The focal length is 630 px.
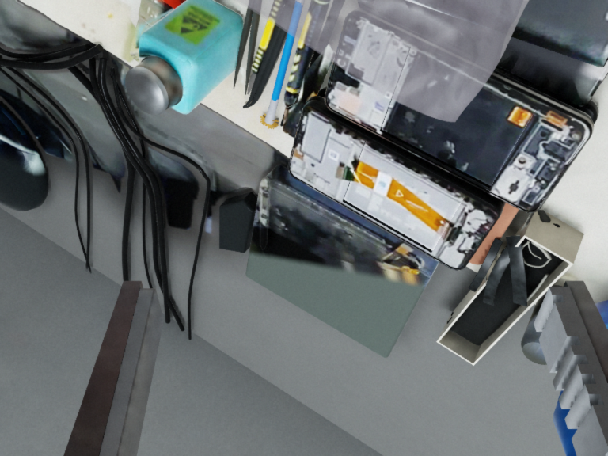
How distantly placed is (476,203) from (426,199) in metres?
0.036

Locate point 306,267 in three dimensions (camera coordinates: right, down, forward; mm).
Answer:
(3, 35, 568)

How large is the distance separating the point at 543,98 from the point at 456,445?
45.5cm

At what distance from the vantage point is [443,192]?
0.421 meters

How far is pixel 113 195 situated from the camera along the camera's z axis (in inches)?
28.56

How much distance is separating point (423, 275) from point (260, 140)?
0.181m

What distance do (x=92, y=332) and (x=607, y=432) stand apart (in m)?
0.806

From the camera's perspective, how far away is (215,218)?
0.650 meters

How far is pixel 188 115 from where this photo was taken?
22.59 inches

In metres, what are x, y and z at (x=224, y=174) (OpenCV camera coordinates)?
(-0.076, -0.051, 0.600)

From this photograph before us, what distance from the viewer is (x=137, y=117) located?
2.016 ft

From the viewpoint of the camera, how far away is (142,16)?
50.7cm

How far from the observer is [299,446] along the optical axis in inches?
30.91

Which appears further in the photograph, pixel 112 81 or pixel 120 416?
pixel 112 81

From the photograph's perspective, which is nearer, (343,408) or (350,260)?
(350,260)

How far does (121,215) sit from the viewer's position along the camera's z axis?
0.745 meters

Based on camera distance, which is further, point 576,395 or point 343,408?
point 343,408
